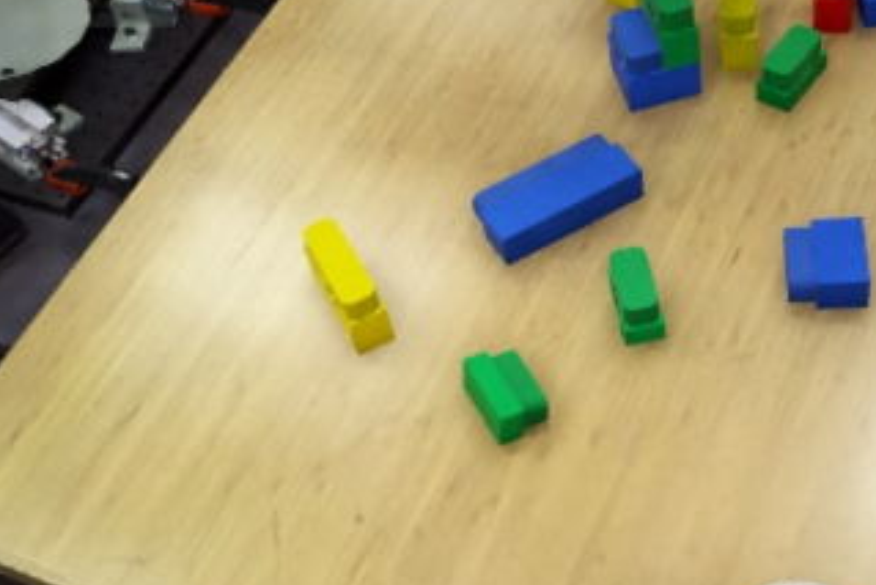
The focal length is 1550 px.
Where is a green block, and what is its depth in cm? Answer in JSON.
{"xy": [498, 396], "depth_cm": 111.1}
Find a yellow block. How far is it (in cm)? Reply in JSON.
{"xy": [740, 48], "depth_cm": 131.2}
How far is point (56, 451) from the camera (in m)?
1.18
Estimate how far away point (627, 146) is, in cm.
129.4
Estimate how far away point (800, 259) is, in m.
1.15
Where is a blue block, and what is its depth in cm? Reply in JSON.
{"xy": [597, 168], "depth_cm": 123.9}
